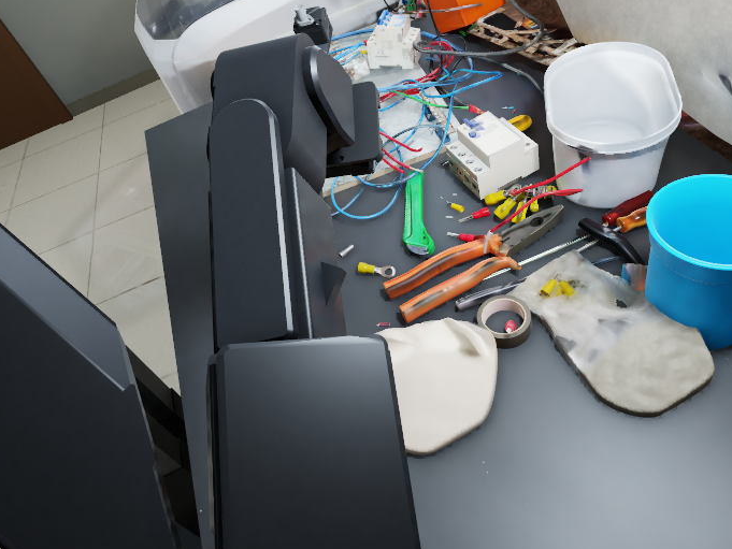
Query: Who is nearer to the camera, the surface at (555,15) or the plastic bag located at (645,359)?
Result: The plastic bag located at (645,359)
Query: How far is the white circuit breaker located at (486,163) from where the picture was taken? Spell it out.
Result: Sixty-eight centimetres
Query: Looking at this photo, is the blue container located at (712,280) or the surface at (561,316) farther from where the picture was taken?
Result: The surface at (561,316)
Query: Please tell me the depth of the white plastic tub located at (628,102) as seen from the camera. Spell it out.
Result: Seventy-one centimetres
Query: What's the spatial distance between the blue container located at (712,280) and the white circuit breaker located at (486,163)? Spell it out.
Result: Twenty-nine centimetres
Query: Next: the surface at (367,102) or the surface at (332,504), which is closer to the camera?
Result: The surface at (332,504)
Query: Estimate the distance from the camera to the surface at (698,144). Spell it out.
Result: Sixty-eight centimetres
